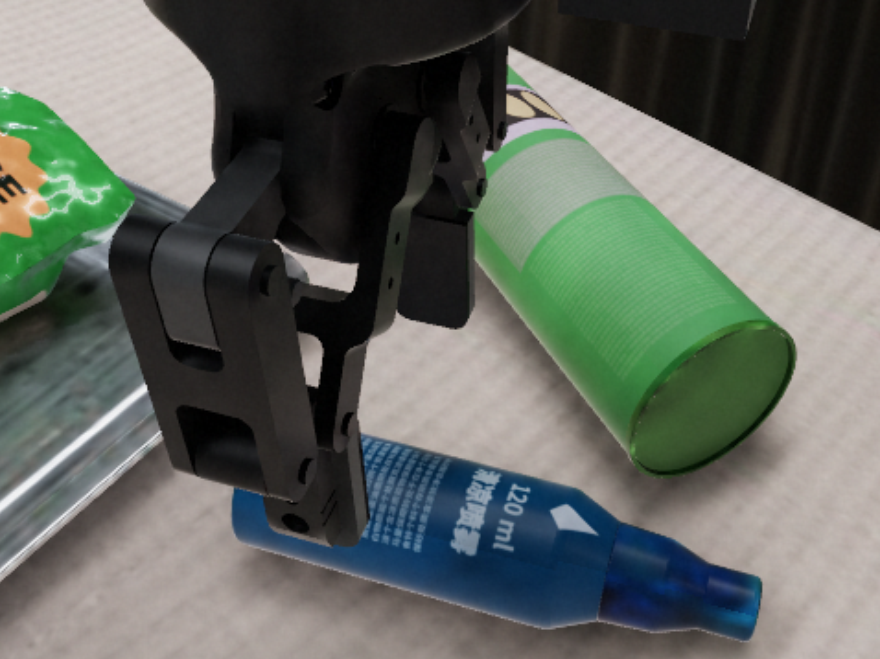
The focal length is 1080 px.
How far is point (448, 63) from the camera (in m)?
0.221
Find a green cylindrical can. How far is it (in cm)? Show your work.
Location: (566, 223)
Opposite edges: (541, 342), (663, 215)
Size in the image = √((663 - 541)² + (342 - 215)²) = 176 px
Actual size ≈ 6.3 cm
Distance = focal length × actual size / size in the image = 1080 × 6.3 / 176 = 38.7 cm
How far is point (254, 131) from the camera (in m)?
0.184
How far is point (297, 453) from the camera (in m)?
0.195
